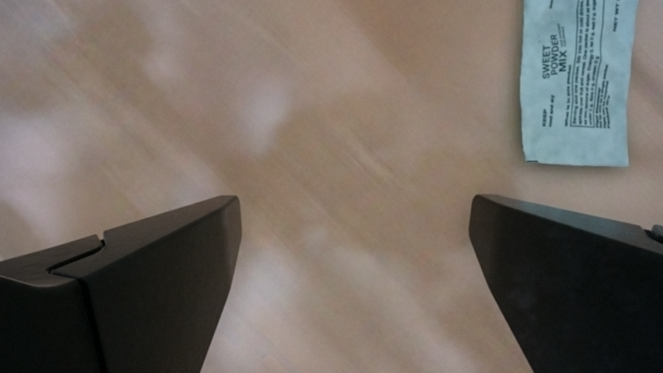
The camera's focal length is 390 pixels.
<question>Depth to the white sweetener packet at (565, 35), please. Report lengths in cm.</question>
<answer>11.3 cm</answer>
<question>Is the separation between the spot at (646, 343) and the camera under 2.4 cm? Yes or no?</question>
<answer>no</answer>
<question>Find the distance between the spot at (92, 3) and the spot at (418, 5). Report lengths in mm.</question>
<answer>102 mm</answer>
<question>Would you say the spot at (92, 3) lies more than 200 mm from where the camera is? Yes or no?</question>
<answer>no</answer>
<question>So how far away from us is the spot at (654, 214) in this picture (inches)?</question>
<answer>4.7 in</answer>
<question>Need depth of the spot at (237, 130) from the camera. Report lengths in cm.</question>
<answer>12.4 cm</answer>
